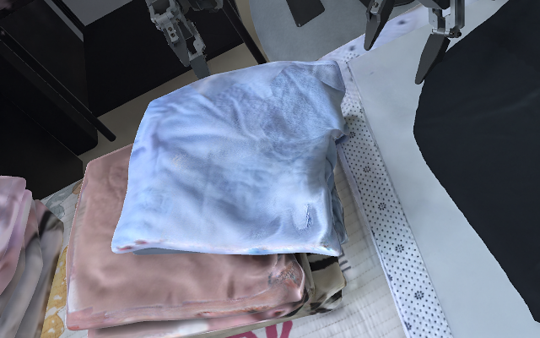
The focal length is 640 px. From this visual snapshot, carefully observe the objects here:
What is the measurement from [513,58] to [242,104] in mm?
331

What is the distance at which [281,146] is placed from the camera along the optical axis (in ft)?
2.516

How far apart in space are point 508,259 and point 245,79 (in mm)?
407

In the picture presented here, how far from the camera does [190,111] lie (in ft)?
2.692

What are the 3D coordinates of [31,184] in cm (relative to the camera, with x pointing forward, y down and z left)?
(139.2, 3.4, 51.8)

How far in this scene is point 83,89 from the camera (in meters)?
1.726

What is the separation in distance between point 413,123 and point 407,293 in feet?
0.686

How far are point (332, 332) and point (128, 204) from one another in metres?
0.282

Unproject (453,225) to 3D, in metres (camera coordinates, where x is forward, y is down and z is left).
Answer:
(0.677, 0.059, -0.194)

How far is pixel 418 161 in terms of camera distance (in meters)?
0.732

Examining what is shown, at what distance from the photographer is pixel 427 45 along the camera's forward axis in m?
0.727

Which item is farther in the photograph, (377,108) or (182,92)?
(182,92)

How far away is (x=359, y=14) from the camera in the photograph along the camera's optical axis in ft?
3.766

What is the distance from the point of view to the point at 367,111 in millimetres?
796

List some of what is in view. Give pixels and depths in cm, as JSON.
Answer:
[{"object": "light blue folded garment", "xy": [277, 182], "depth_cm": 71.6}, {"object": "grey board", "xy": [435, 218], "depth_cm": 68.9}]

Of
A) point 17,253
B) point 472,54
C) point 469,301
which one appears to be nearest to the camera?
point 469,301

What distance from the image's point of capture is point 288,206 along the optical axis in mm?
683

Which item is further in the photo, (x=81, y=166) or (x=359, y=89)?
(x=81, y=166)
